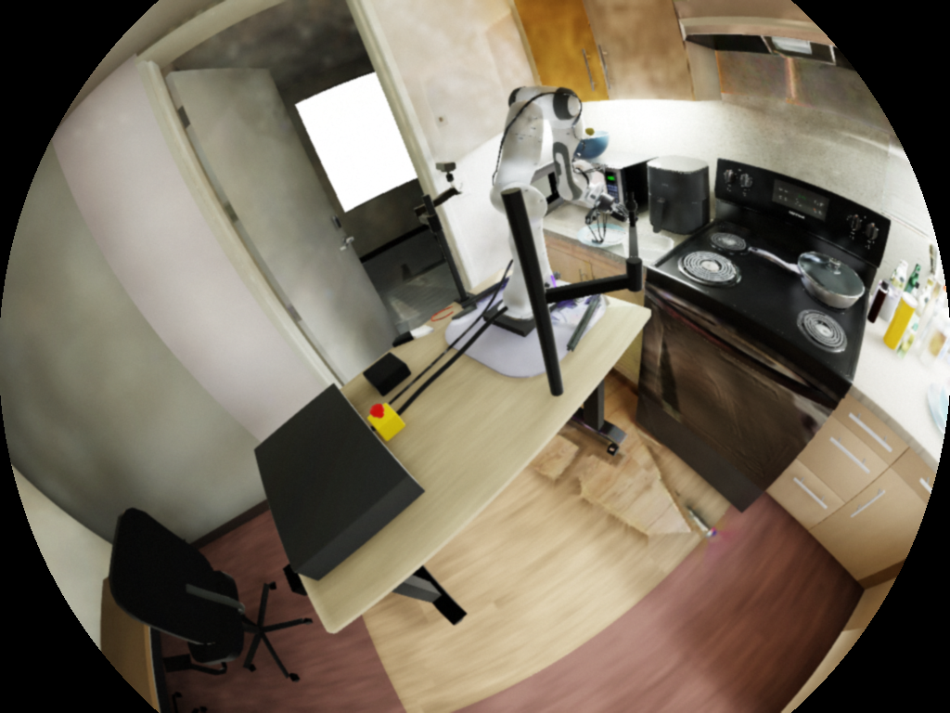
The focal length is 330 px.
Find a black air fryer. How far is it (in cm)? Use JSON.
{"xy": [686, 175], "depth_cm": 96.2}
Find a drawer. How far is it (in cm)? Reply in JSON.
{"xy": [822, 456], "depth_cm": 62.8}
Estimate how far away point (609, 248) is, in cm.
123.4
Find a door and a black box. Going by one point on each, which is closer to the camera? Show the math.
Door: at (264, 175), depth ≈ 131.7 cm
Black box: at (393, 367), depth ≈ 99.0 cm
Depths: 99.0 < 131.7
Closer to the camera: black box
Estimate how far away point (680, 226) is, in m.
1.122
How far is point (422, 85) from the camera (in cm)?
106.9
